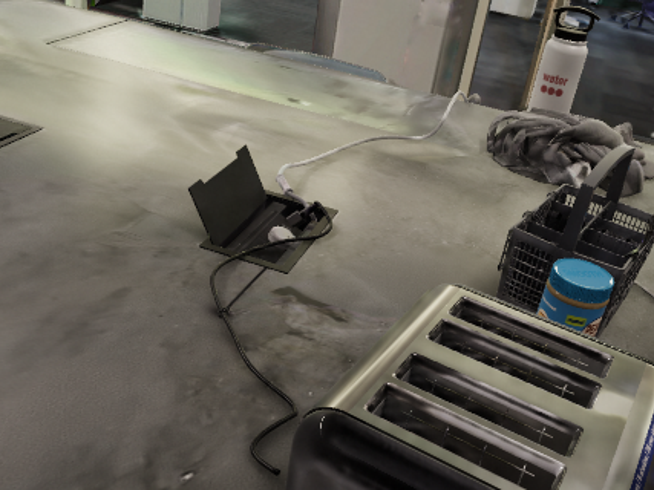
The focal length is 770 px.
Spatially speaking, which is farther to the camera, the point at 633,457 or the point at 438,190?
the point at 438,190

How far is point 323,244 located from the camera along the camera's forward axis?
1.147 m

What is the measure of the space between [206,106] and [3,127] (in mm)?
412

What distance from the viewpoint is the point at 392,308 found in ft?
3.340

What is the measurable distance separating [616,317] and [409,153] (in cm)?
58.1

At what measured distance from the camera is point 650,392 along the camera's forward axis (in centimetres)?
61.5

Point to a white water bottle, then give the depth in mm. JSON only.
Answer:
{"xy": [558, 58], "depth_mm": 1655}

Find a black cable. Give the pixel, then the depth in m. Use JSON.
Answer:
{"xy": [299, 218], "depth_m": 1.216}

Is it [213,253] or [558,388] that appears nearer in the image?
[558,388]

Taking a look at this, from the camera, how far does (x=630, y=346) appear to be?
1.019m

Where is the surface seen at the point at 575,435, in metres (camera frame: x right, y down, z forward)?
(0.181, 0.139, 0.560)

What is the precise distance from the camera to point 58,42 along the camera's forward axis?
1.852m

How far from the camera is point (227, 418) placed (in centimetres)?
78.9

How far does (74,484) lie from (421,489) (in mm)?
348

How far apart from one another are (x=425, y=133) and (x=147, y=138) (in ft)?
1.957

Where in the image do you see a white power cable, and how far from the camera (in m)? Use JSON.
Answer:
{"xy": [285, 192], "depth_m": 1.244}

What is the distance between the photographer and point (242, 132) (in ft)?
4.919

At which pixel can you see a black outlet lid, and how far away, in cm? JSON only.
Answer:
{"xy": [228, 195], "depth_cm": 115.7}

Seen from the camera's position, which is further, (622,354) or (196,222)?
(196,222)

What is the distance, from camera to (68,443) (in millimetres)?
728

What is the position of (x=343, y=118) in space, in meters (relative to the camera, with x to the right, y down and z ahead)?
(0.037, -0.274, 1.666)
